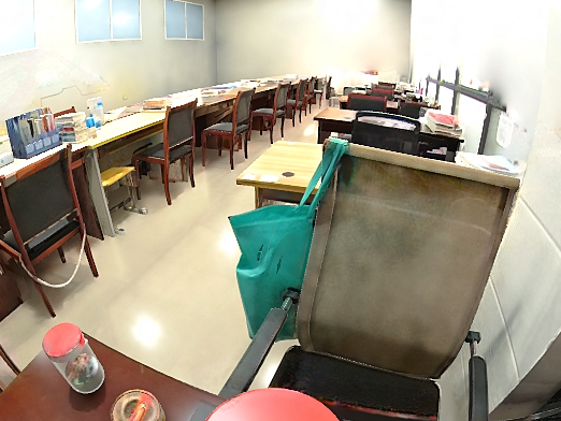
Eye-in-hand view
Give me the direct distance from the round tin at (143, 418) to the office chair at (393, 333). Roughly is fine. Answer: approx. 63 cm
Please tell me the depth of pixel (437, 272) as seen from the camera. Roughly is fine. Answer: approx. 65 cm
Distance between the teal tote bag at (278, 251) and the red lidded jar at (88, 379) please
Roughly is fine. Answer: approx. 51 cm
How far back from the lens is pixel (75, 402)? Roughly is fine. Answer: approx. 35 cm
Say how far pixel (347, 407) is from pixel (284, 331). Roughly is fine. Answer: approx. 29 cm
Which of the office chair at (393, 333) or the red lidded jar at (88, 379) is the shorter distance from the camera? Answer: the red lidded jar
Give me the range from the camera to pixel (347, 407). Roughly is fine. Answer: approx. 68 cm
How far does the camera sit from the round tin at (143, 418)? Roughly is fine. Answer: approx. 33 cm
